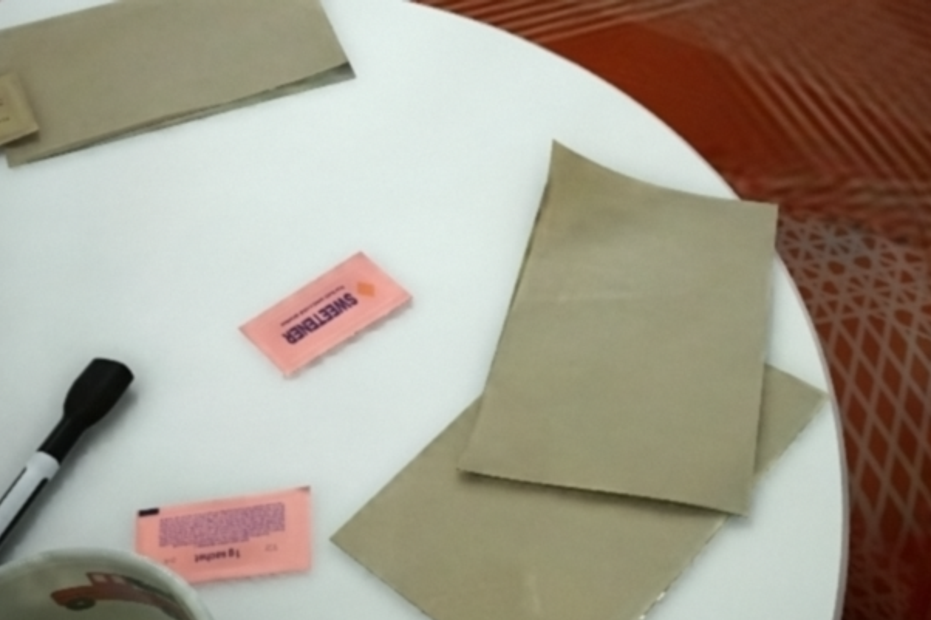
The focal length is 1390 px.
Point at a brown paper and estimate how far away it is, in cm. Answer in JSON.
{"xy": [673, 419], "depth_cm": 52.7}
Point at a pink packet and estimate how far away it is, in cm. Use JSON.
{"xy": [313, 334], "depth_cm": 56.2}
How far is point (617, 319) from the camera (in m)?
0.561
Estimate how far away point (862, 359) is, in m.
0.897
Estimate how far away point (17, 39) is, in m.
0.700
